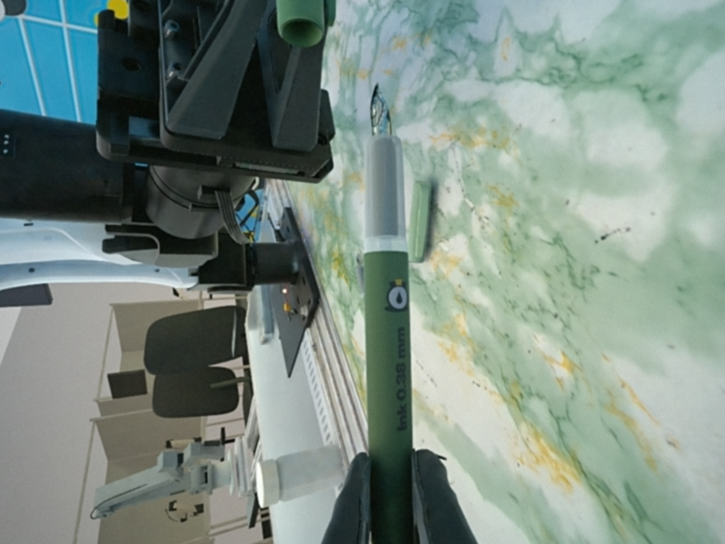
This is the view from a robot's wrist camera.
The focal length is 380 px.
**Question:** How far is it, along the gripper's heading, from the fingertips to the white bottle @ (291, 469)?
**Answer:** 212 mm

**Question:** Is the white bottle @ (291, 469) positioned to the left or right of the gripper in this frame?
**Answer:** Left

**Question:** Is the gripper going to be short of the light green pen cap @ (414, 249) even after moving 100 mm in the direction it points?
**Answer:** Yes

